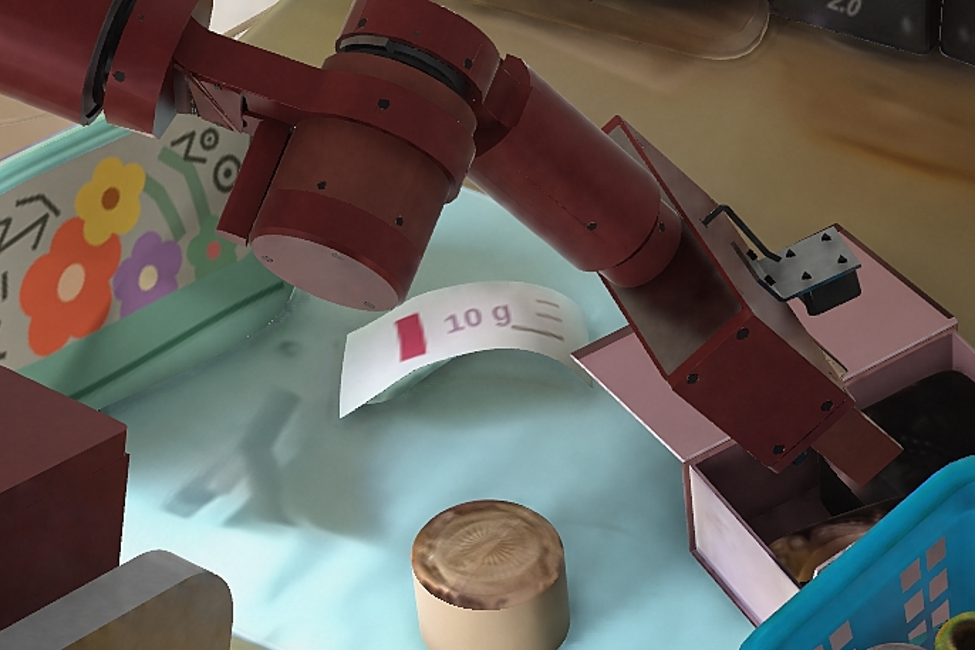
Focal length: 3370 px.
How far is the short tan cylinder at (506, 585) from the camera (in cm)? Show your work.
Real span ≈ 6.6 cm
Edge pixels: (415, 595), (566, 579)
Span in the image = sqrt((566 - 415)^2 + (595 - 579)^2) = 152 px
Distance = focal length * real span / span in the image = 3370 * 6.6 / 152 = 146.3 cm
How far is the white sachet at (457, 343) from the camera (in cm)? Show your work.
Real span ≈ 11.6 cm
Edge pixels: (344, 357), (586, 328)
Span in the image = sqrt((586 - 344)^2 + (357 - 328)^2) = 244 px
Distance = focal length * real span / span in the image = 3370 * 11.6 / 244 = 160.2 cm
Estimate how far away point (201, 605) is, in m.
0.83
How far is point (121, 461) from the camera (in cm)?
85.1
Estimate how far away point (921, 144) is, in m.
1.68
